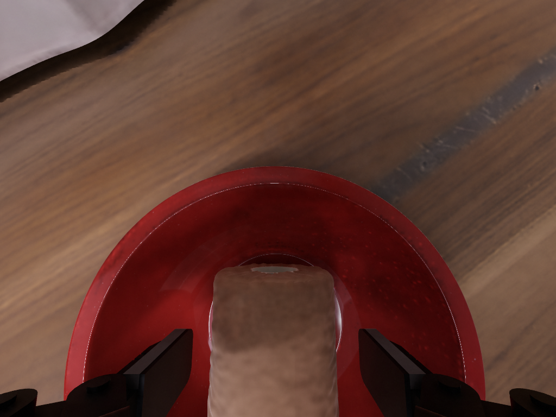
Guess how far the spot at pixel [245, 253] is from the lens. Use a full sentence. Relative to the camera, the spot at pixel [245, 253] sits at a depth of 140mm.
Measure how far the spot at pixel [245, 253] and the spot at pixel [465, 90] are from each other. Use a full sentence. A straight line from the spot at pixel [245, 253] to the spot at pixel [465, 90] would be 198mm long.
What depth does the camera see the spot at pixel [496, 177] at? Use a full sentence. Looking through the camera, the spot at pixel [496, 177] is about 152mm away.
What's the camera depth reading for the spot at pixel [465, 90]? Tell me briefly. The spot at pixel [465, 90] sits 161mm from the camera.
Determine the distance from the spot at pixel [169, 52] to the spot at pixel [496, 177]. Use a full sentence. The 3D distance between the spot at pixel [169, 52] and the spot at pixel [496, 177] comes to 254mm.
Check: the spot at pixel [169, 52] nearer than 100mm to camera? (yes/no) no
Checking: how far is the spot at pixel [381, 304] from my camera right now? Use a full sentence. The camera sees the spot at pixel [381, 304] at a depth of 123mm.
